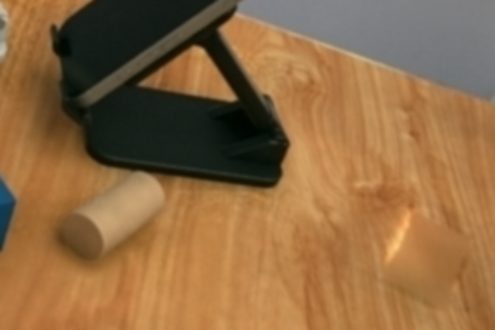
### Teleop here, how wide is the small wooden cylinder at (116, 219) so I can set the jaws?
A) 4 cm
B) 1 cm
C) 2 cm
C

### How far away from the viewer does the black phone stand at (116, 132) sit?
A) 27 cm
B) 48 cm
B

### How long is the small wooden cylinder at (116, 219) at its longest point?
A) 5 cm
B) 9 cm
A

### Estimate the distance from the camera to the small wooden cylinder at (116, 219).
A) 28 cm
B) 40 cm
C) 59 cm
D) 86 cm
B

